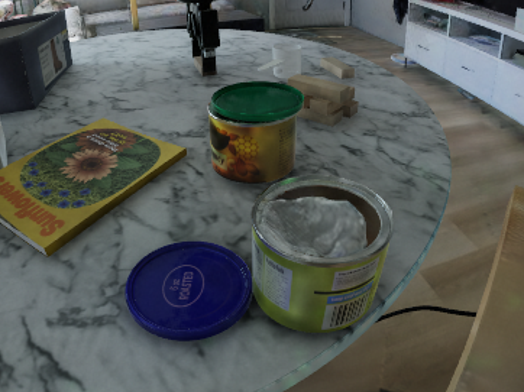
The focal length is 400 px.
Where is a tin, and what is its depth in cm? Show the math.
Pixel: (265, 146)
Opposite edges: (209, 141), (295, 146)
Size in the image = √((295 − 209)² + (146 − 141)²) = 86 px
True size ≈ 7.9 cm
Depth = focal length × true size ÷ size in the image = 400 × 7.9 ÷ 86 = 36.7 cm
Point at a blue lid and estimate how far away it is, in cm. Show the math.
Pixel: (180, 281)
Opposite edges: (124, 291), (252, 291)
Size in the image = 252 − 124 = 128 px
True size ≈ 8.5 cm
Depth = focal length × true size ÷ size in the image = 400 × 8.5 ÷ 128 = 26.6 cm
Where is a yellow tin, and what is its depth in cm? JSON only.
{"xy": [320, 281], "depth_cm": 20.1}
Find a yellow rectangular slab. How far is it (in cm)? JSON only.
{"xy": [67, 198], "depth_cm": 34.7}
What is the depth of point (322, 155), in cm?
41.3
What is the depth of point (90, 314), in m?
0.247
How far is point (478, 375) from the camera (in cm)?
20.4
